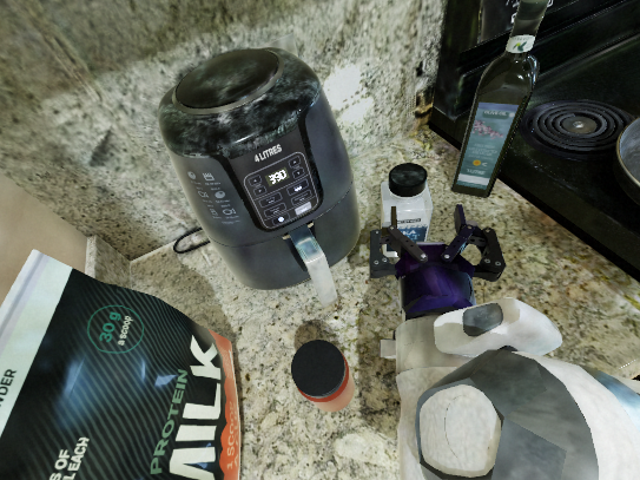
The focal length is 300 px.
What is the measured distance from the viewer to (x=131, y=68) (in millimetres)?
440

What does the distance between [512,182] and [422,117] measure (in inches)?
10.60

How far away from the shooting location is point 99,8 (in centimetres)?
38.5

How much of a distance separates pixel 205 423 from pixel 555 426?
1.106 ft

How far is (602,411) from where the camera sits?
5.36 inches

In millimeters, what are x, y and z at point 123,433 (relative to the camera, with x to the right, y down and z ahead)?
(-183, 179, 252)

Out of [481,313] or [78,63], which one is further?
[78,63]

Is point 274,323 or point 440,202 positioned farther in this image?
point 440,202

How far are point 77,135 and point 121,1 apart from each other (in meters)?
0.207

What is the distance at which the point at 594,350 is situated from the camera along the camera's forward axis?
1.389ft

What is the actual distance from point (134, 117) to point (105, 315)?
353 mm

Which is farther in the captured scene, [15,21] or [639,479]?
[15,21]

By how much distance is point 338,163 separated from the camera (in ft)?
1.341

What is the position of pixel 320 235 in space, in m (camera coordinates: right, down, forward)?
(-0.003, -0.005, 0.458)

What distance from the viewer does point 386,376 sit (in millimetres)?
440

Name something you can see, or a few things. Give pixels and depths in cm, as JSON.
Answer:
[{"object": "black kitchen appliance", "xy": [257, 118], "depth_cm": 32.5}, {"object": "air fryer basket", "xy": [309, 258], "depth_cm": 39.5}, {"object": "dark glass bottle", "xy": [512, 83], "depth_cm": 44.6}]

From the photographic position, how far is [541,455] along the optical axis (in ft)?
0.425

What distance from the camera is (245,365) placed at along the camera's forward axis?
1.581 ft
